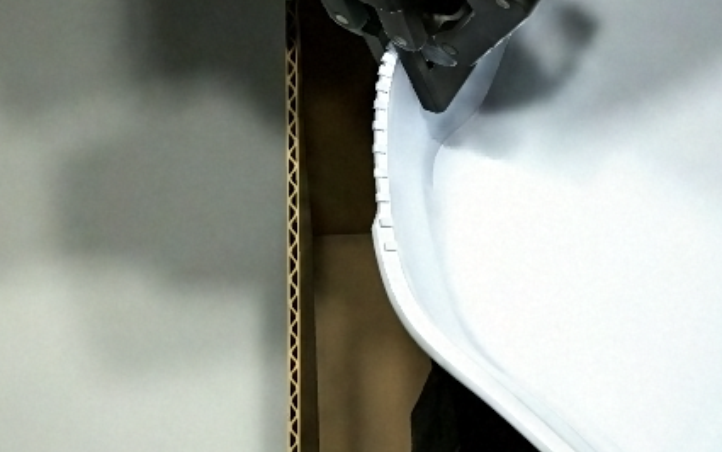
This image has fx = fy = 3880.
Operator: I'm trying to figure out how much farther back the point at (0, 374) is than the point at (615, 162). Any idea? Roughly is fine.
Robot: ~0.2 meters
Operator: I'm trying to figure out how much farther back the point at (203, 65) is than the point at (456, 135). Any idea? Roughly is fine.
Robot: ~0.3 meters
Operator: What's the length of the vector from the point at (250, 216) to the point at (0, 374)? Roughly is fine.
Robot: ~0.1 meters
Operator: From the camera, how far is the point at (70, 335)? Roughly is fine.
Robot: ~1.4 meters
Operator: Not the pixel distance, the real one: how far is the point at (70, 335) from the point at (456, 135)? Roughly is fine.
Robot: ~0.3 meters
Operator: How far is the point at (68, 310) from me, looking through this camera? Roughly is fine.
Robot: ~1.4 meters
